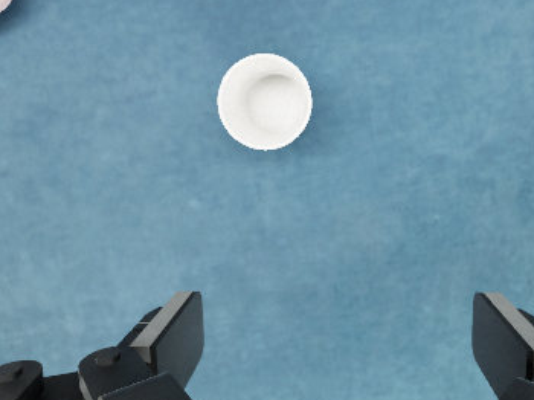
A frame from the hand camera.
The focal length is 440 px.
Question: how wide the white paper cup at pixel (281, 109) is in centimeters? Round it.
Answer: About 7 centimeters

Question: Need depth of the white paper cup at pixel (281, 109) from the camera. Answer in centimeters. Round it.
Answer: About 42 centimeters

